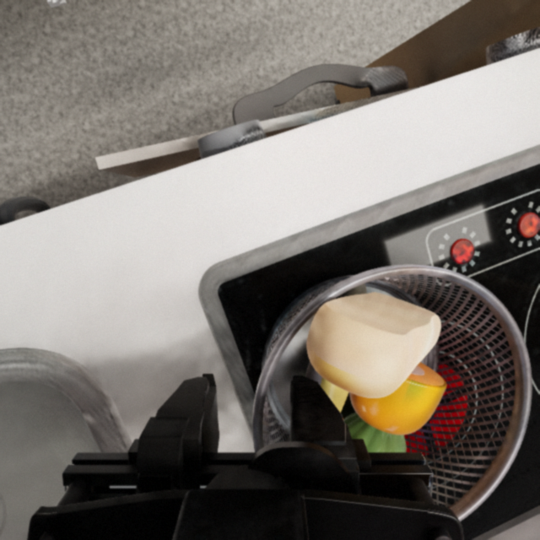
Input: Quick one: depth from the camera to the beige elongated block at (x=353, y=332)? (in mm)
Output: 127 millimeters
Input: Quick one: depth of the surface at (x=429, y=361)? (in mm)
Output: 224 millimeters
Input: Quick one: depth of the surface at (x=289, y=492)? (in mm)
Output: 109 millimeters
